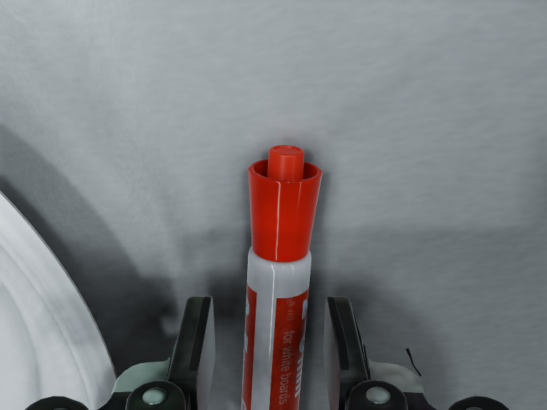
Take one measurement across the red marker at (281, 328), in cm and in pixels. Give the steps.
Actual size ~ 1.7 cm
Edge pixels: (245, 327), (305, 330)
Size in pixels = sqrt((305 - 245)**2 + (330 - 327)**2) = 60 px
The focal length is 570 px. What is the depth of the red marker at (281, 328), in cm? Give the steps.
Distance = focal length * actual size / size in pixels = 570 * 1.7 / 60 = 16.1 cm
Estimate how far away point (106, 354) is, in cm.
14.4
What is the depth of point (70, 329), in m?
0.139
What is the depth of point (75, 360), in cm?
14.3
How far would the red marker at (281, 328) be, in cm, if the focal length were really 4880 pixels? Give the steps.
Distance = focal length * actual size / size in pixels = 4880 * 1.7 / 60 = 138.3 cm
